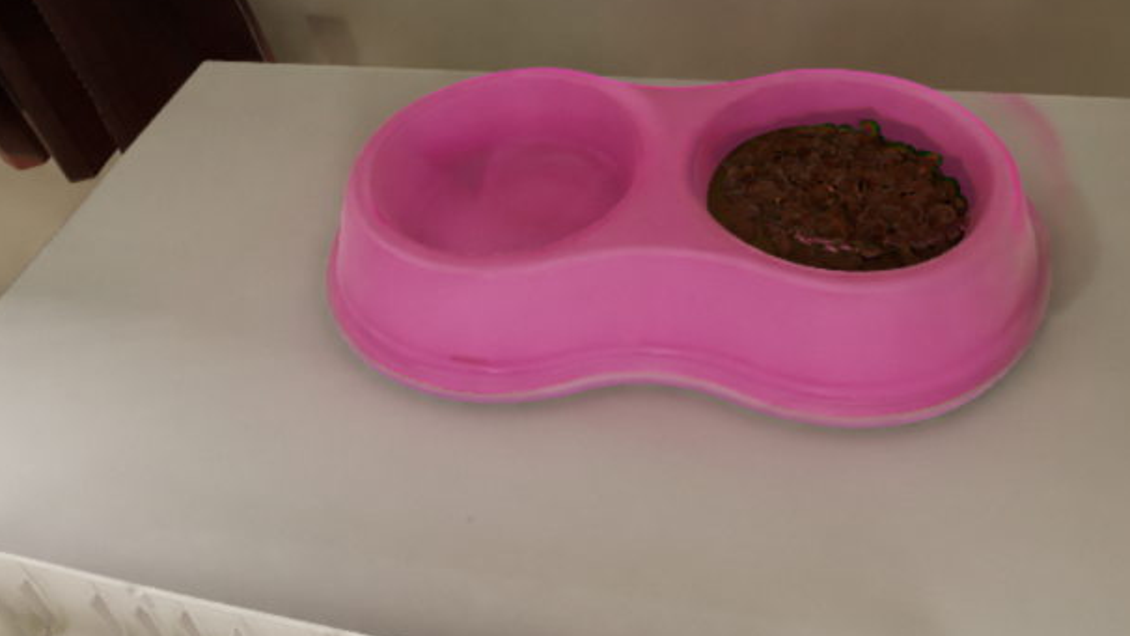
> Depth of the pink double bowl at (547, 252) from the viewer? Answer in a sentence.
I'd estimate 25.2cm.
> how long the pink double bowl at (547, 252) in real life
Tell me briefly.
Around 20.5cm long.
